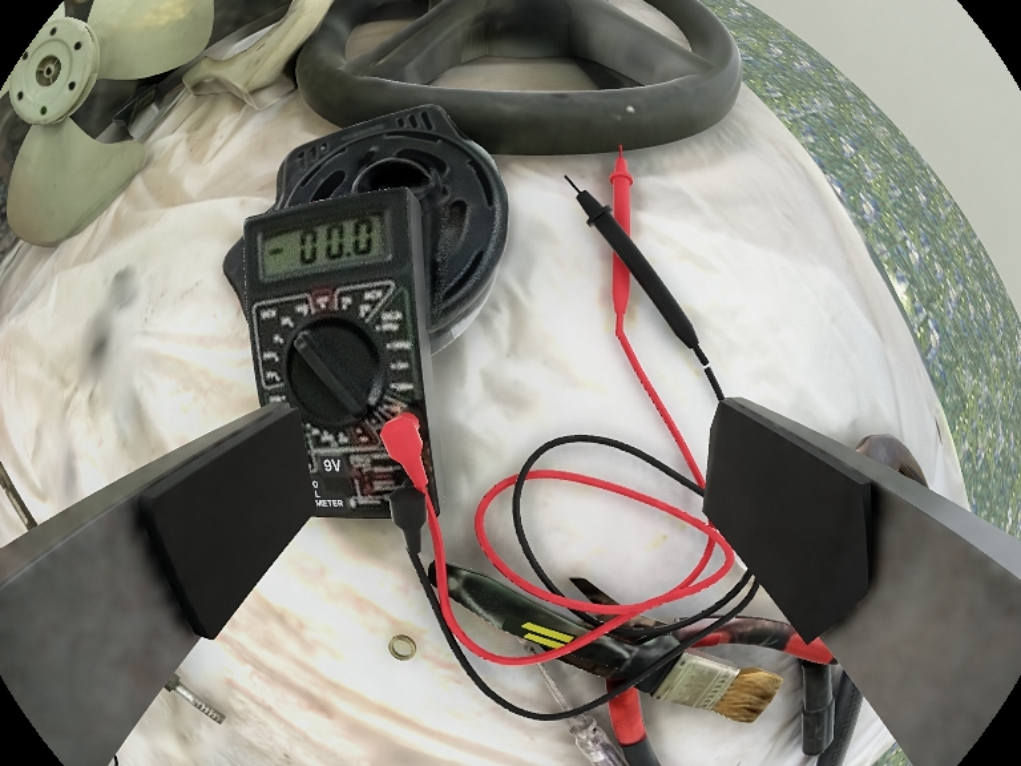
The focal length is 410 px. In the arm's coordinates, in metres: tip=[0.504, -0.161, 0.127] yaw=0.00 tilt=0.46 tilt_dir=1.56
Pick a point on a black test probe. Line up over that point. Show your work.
Black test probe: pixel (626, 245)
Where the gripper would land: (508, 474)
Error right in the image ≈ 0.057 m
Error up in the image ≈ 0.102 m
Image right, in the arm's axes = (cos(yaw), sin(yaw)) = (cos(0.00), sin(0.00)) = (1.000, 0.000)
Image up, in the arm's axes = (-sin(yaw), cos(yaw)) = (0.000, 1.000)
Move = error right · image right + error up · image up = 0.057 · (1.000, 0.000) + 0.102 · (0.000, 1.000) = (0.057, 0.102) m
New position = tip + move = (0.504, -0.161) + (0.057, 0.102) = (0.561, -0.059) m
Length of the move = √(0.057² + 0.102²) = 0.117 m
Lined up already (within 0.02 m)? 0.117 ≥ 0.02, so no
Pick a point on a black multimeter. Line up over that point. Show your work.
Black multimeter: pixel (380, 419)
Where the gripper would land: (508, 474)
Error right in the image ≈ -0.045 m
Error up in the image ≈ 0.019 m
Image right, in the arm's axes = (cos(yaw), sin(yaw)) = (cos(0.00), sin(0.00)) = (1.000, 0.000)
Image up, in the arm's axes = (-sin(yaw), cos(yaw)) = (0.000, 1.000)
Move = error right · image right + error up · image up = -0.045 · (1.000, 0.000) + 0.019 · (0.000, 1.000) = (-0.045, 0.019) m
New position = tip + move = (0.504, -0.161) + (-0.045, 0.019) = (0.459, -0.142) m
Length of the move = √((-0.045)² + 0.019²) = 0.049 m
Lined up already (within 0.02 m)? 0.049 ≥ 0.02, so no
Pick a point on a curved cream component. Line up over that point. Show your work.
Curved cream component: pixel (269, 65)
Where the gripper would land: (508, 474)
Error right in the image ≈ -0.184 m
Error up in the image ≈ 0.289 m
Image right, in the arm's axes = (cos(yaw), sin(yaw)) = (cos(0.00), sin(0.00)) = (1.000, 0.000)
Image up, in the arm's axes = (-sin(yaw), cos(yaw)) = (0.000, 1.000)
Move = error right · image right + error up · image up = -0.184 · (1.000, 0.000) + 0.289 · (0.000, 1.000) = (-0.184, 0.289) m
New position = tip + move = (0.504, -0.161) + (-0.184, 0.289) = (0.320, 0.128) m
Length of the move = √((-0.184)² + 0.289²) = 0.343 m
Lined up already (within 0.02 m)? 0.343 ≥ 0.02, so no
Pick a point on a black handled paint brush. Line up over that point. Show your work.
Black handled paint brush: pixel (694, 672)
Where the gripper would land: (508, 474)
Error right in the image ≈ 0.078 m
Error up in the image ≈ -0.091 m
Image right, in the arm's axes = (cos(yaw), sin(yaw)) = (cos(0.00), sin(0.00)) = (1.000, 0.000)
Image up, in the arm's axes = (-sin(yaw), cos(yaw)) = (0.000, 1.000)
Move = error right · image right + error up · image up = 0.078 · (1.000, 0.000) + (-0.091) · (0.000, 1.000) = (0.078, -0.091) m
New position = tip + move = (0.504, -0.161) + (0.078, -0.091) = (0.582, -0.252) m
Length of the move = √(0.078² + (-0.091)²) = 0.120 m
Lined up already (within 0.02 m)? 0.120 ≥ 0.02, so no
